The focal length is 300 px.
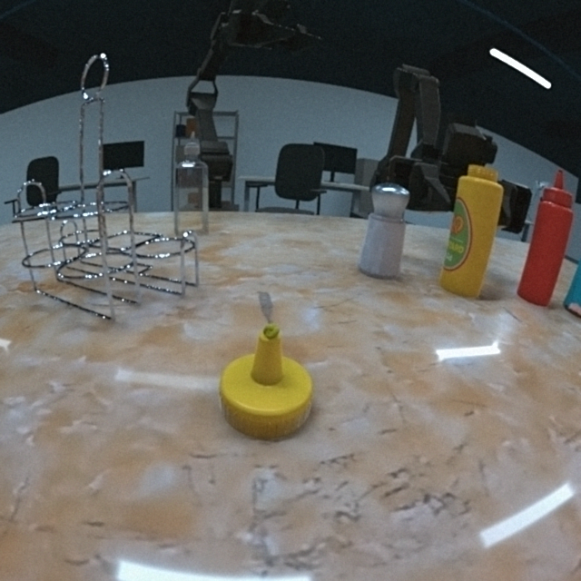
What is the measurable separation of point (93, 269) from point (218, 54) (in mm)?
590

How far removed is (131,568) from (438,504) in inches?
3.94

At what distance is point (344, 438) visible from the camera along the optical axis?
10.5 centimetres

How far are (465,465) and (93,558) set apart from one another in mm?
135

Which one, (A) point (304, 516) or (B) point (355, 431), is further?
(B) point (355, 431)

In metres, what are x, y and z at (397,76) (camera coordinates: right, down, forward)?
(0.222, -0.445, 0.473)

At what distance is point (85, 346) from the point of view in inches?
5.52

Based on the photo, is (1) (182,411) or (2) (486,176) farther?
(2) (486,176)

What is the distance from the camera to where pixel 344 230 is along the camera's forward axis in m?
0.503

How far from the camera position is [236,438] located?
0.102 m

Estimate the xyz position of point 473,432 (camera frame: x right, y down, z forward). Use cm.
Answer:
(8.3, 6.4, 10.5)

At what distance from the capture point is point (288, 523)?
0.071 metres

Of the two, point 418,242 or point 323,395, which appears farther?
point 418,242

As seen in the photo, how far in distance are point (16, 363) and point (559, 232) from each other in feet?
1.523

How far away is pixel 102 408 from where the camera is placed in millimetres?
103

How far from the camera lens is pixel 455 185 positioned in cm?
31.4

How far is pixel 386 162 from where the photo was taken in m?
0.635
